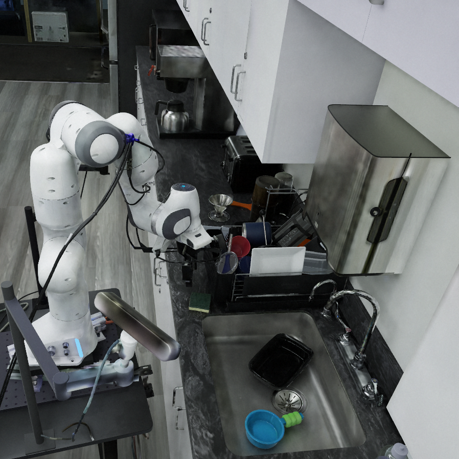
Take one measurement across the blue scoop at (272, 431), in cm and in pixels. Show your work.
True size: about 9.8 cm
Opposite edges: (272, 447), (274, 414)
Size in pixels = sqrt((274 - 272)^2 + (447 - 414)^2) = 33 px
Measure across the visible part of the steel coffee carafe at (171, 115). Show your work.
True size: about 16.7 cm
Opposite edges: (171, 100), (171, 130)
Size in pixels = 130 - 100 = 30 px
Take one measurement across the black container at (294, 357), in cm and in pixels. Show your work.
True size: about 15.7 cm
Opposite edges: (264, 345), (297, 375)
Size in pixels = sqrt((297 - 264)^2 + (375 - 345)^2) = 45 px
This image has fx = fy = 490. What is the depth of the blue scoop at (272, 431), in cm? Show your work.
Distance from the camera = focal length * true size / size in pixels = 490 * 9.8 / 33 = 145.5 cm
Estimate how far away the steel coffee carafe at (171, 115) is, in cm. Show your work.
Distance from the camera = focal length * true size / size in pixels = 490 * 16.7 / 30 = 272.8 cm
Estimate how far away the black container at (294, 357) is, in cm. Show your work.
Distance from the camera = focal length * true size / size in pixels = 490 * 15.7 / 45 = 171.0 cm
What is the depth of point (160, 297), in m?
2.383
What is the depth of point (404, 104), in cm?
135.5
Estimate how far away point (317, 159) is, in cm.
146.0
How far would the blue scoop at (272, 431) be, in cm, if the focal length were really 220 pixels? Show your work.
Distance from the camera = focal length * true size / size in pixels = 220 * 9.8 / 33 = 65.3 cm
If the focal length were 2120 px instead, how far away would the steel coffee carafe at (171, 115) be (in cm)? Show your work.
Distance from the camera = focal length * true size / size in pixels = 2120 * 16.7 / 30 = 1180.1 cm
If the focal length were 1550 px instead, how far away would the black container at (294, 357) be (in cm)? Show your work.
Distance from the camera = focal length * true size / size in pixels = 1550 * 15.7 / 45 = 540.8 cm
